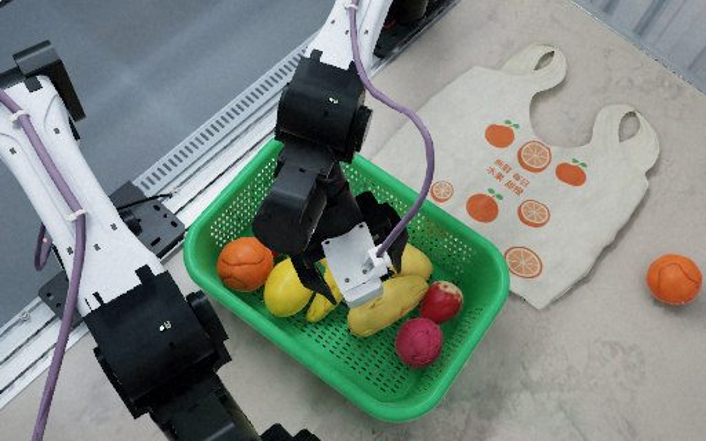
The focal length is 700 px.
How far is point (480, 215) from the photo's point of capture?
1.003 metres

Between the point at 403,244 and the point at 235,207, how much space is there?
0.263 m

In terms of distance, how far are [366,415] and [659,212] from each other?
53.9cm

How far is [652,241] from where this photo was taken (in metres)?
1.028

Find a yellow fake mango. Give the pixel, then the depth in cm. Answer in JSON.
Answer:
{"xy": [364, 316], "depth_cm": 90.3}

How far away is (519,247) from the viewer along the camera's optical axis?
3.246 feet

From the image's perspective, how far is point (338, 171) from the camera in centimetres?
64.9

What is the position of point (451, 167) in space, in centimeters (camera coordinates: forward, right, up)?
(102.9, 14.6, 7.8)

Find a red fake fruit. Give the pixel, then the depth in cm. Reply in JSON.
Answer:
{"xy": [440, 294], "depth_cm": 91.2}

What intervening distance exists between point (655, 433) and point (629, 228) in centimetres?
29.5

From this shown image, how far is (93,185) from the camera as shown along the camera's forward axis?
19.88 inches

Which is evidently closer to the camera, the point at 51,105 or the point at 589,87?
the point at 51,105

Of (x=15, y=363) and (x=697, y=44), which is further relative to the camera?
(x=697, y=44)

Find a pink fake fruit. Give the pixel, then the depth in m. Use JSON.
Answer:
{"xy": [425, 347], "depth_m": 0.874}

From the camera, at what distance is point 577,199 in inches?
40.09

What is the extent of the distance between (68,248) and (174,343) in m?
0.100

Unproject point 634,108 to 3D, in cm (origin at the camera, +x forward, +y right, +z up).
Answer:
(112.7, 45.6, 18.2)

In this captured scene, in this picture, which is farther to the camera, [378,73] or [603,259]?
[378,73]

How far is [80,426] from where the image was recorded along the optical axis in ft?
2.839

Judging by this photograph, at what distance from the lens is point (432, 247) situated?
0.956 metres

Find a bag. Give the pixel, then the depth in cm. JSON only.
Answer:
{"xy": [499, 193], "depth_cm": 101.5}

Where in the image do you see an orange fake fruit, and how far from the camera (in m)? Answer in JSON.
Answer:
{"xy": [237, 269], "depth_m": 0.888}
